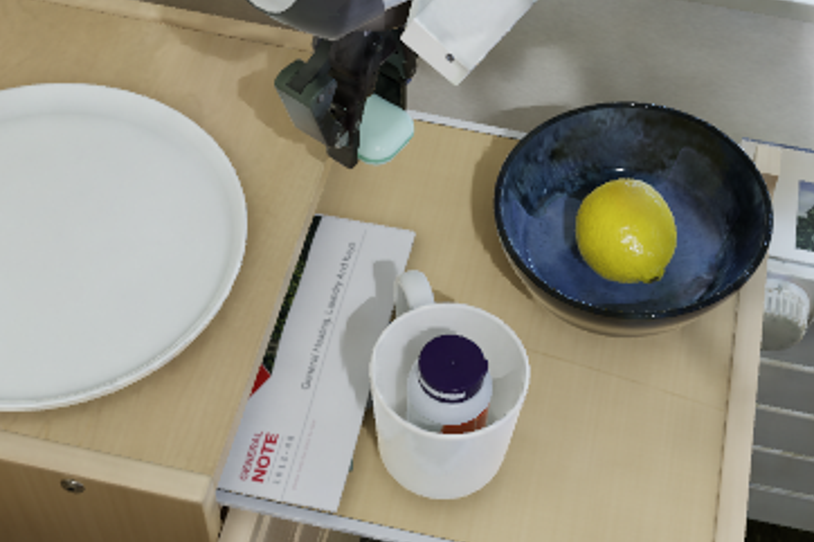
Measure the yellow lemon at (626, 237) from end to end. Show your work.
Real size ≈ 6.9 cm
Edges: (626, 179), (626, 282)
Apparent size = 282 − 179 = 103 px
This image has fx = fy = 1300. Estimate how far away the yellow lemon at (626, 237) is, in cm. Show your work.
Depth = focal length × real size / apparent size = 1300 × 6.9 / 103 = 87.1 cm
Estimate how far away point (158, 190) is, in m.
0.883
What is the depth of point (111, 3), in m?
0.993
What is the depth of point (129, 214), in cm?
86.9
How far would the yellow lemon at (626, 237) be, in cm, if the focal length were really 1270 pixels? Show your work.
Depth = focal length × real size / apparent size = 1270 × 6.9 / 103 = 85.1 cm
